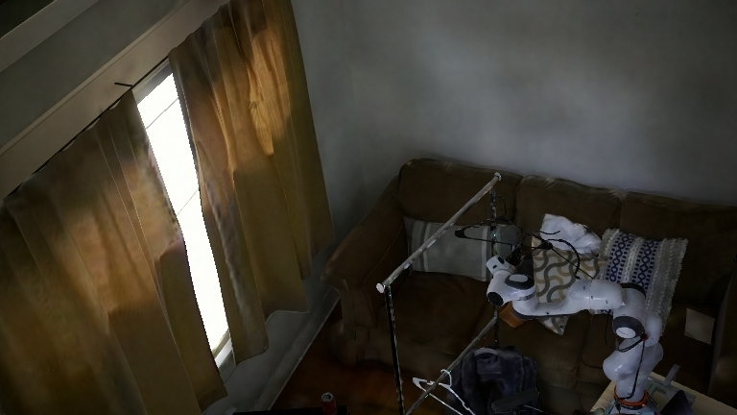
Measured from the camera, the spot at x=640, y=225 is 15.2 ft away.
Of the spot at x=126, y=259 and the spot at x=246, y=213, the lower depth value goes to the spot at x=126, y=259.
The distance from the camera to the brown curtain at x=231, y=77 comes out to 12.1 ft.
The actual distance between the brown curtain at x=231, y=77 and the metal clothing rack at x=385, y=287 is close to 3.7 ft.
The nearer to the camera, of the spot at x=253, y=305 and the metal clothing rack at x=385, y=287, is the metal clothing rack at x=385, y=287.
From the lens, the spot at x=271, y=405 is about 16.2 ft away.
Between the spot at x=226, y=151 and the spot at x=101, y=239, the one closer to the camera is the spot at x=101, y=239.
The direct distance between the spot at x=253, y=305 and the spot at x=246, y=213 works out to 1.4 ft.
